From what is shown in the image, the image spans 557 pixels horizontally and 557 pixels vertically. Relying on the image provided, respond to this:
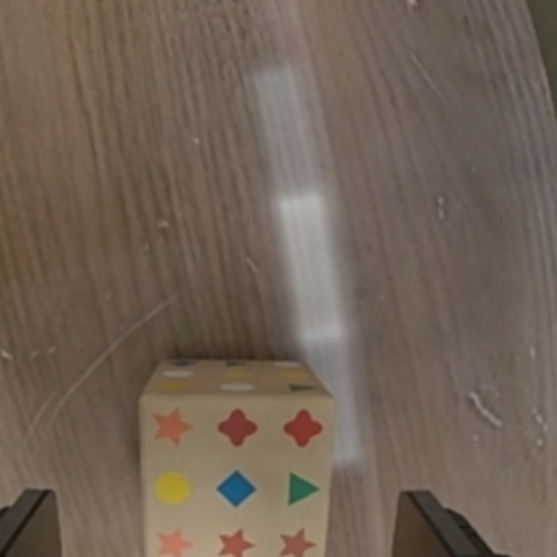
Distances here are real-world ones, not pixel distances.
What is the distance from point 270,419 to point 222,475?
0.022 metres

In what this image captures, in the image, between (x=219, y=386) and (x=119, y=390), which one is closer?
(x=219, y=386)

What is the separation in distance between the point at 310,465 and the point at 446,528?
6.1 cm

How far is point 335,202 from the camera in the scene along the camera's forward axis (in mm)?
225

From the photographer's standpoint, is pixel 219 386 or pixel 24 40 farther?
pixel 24 40

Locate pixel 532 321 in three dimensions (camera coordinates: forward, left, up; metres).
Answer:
(0.235, -0.106, -0.014)

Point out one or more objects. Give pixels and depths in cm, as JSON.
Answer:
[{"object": "multicoloured puzzle cube", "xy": [233, 465], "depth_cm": 16.8}]

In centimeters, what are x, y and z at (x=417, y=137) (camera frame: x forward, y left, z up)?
(22.7, -5.4, 5.6)

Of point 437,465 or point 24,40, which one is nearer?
point 24,40

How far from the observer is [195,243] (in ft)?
0.726

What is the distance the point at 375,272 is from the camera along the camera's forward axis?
22.8cm

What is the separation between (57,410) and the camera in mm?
219

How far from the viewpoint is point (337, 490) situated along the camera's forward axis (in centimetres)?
23.0

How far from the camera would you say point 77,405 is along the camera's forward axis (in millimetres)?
219

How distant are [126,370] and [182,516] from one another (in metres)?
0.071

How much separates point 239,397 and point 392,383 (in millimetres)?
84

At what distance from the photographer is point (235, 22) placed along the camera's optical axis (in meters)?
0.219

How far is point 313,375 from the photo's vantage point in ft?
0.647
